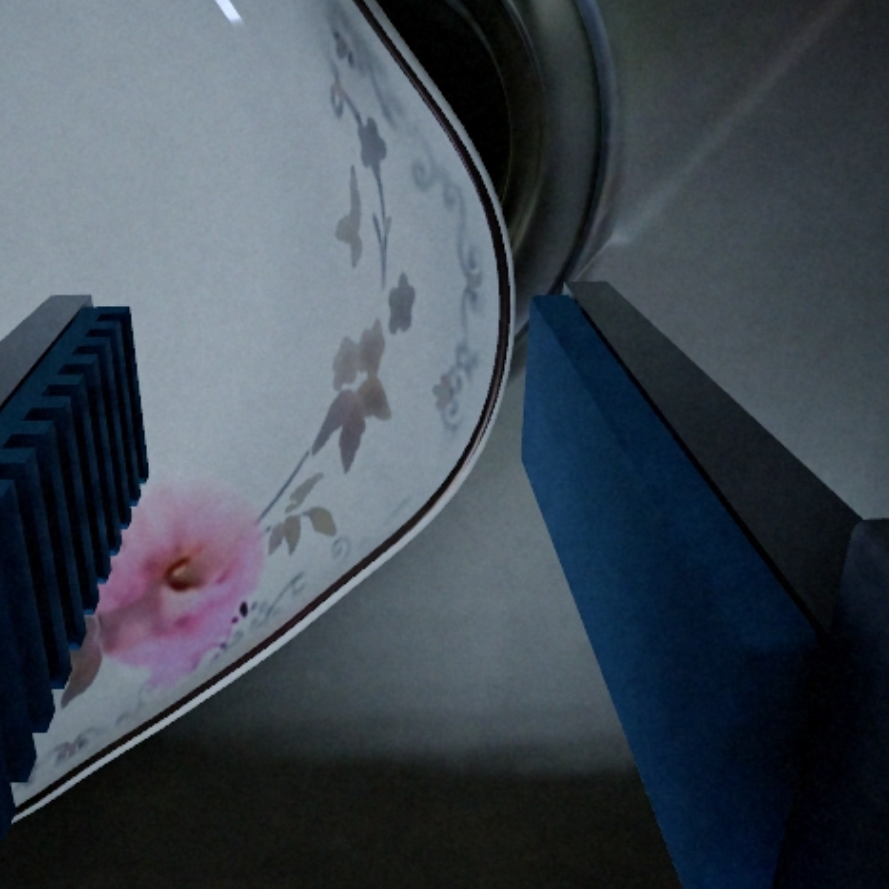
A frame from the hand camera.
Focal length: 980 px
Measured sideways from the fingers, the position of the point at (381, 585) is 0.01 m to the right.
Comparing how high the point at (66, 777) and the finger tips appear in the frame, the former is lower.
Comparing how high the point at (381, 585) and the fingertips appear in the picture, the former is lower.
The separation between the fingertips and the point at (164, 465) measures 0.11 m.
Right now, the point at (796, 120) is 0.11 m from the gripper tips.
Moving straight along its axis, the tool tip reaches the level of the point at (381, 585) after 0.08 m.
